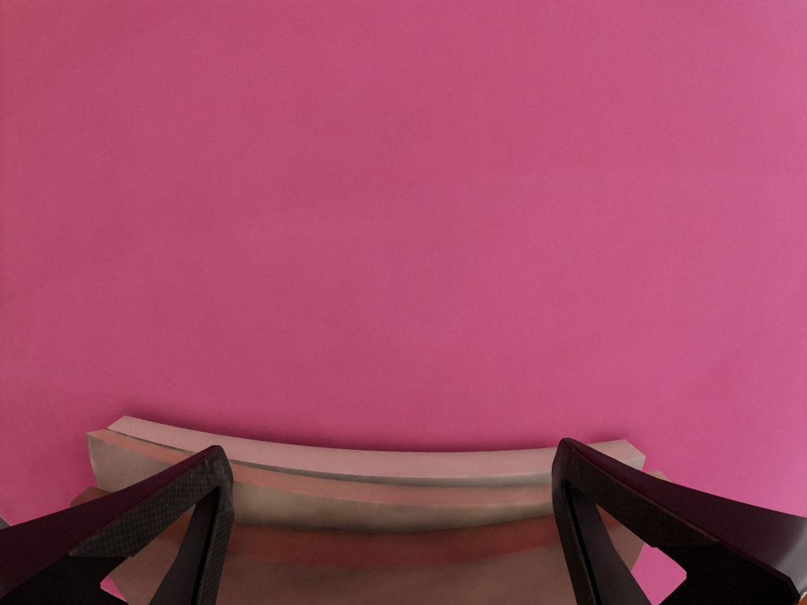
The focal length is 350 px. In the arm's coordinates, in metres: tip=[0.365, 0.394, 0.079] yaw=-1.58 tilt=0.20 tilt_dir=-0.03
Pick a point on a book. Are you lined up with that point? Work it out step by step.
Book: at (290, 497)
Where the gripper would land: (387, 406)
Offset right in the picture: about -0.034 m
Offset up in the picture: about -0.020 m
Picture right, in the arm's axes = (cos(yaw), sin(yaw)) = (cos(-1.58), sin(-1.58)) = (-0.009, -1.000)
Picture up, in the arm's axes = (-sin(yaw), cos(yaw)) = (1.000, -0.009)
Move = offset right * picture right + offset up * picture up = -0.034 * (-0.009, -1.000) + (-0.020) * (1.000, -0.009) = (-0.020, 0.034) m
New position = tip + move = (0.365, 0.394) + (-0.020, 0.034) = (0.345, 0.428) m
Distance to move = sqrt((-0.020)^2 + 0.034^2) = 0.039 m
Lined up (within 0.02 m)? 0.039 >= 0.02, so no
